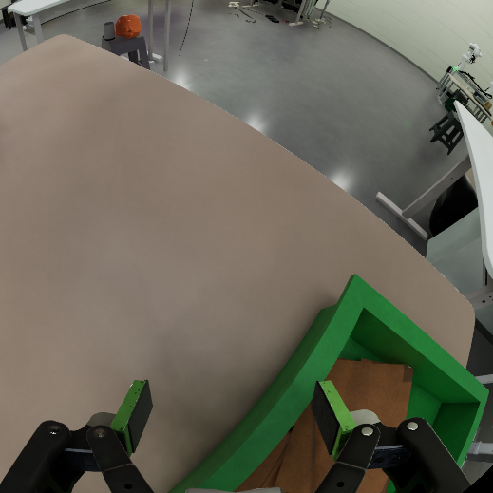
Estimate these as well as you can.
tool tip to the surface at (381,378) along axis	0.072 meters.
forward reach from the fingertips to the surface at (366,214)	0.214 meters.
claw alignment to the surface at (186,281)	0.045 meters to the left and 0.027 meters up.
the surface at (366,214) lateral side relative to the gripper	Right.
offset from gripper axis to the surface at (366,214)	0.196 meters to the right and 0.093 meters up.
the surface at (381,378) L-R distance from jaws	0.155 meters to the right.
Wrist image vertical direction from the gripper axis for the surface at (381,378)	Down.
